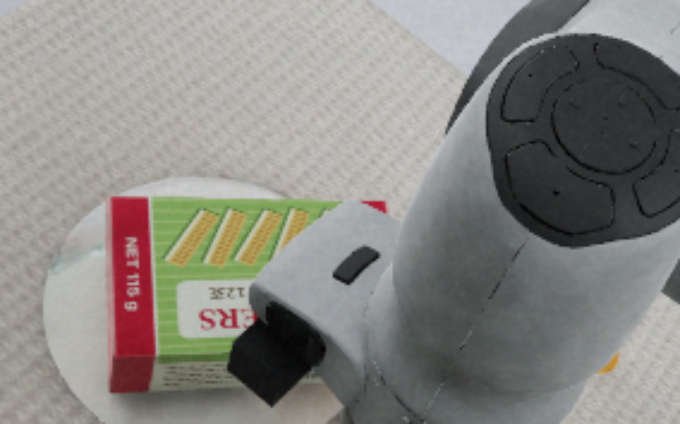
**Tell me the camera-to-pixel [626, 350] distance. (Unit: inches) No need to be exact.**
29 inches

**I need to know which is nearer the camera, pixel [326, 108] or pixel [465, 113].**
pixel [465, 113]

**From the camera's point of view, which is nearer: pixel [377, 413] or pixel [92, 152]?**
pixel [377, 413]

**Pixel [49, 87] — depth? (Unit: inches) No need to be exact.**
30 inches

